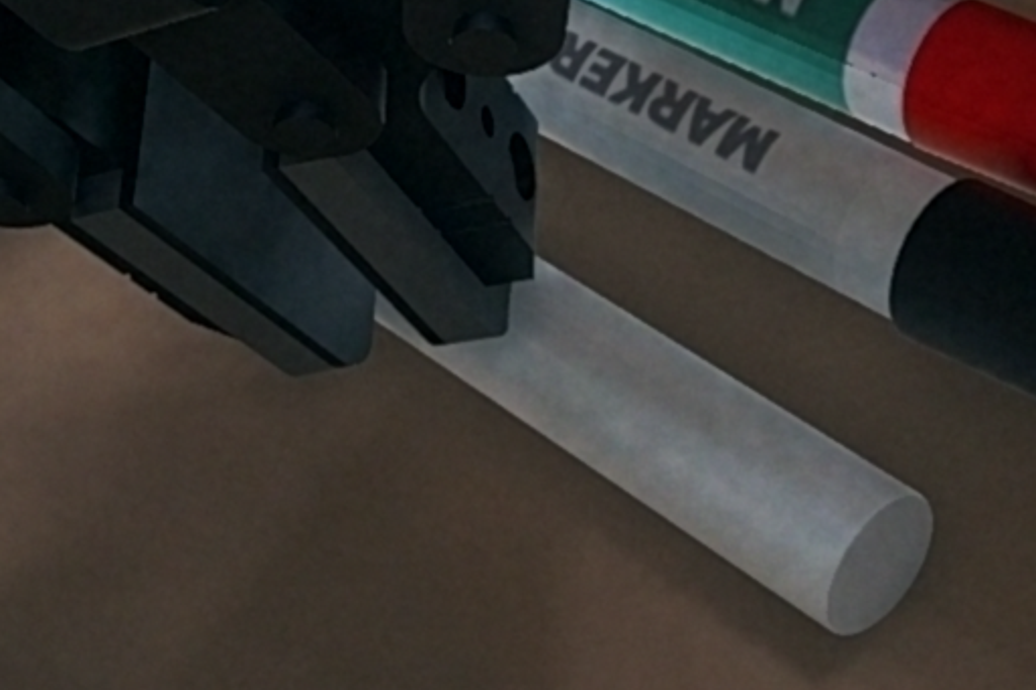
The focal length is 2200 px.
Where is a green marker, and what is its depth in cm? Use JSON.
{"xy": [775, 23], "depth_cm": 22.1}
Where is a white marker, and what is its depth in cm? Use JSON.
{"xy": [614, 411], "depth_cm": 20.5}
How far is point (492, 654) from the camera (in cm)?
21.5
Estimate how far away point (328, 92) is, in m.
0.170
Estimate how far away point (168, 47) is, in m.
0.164
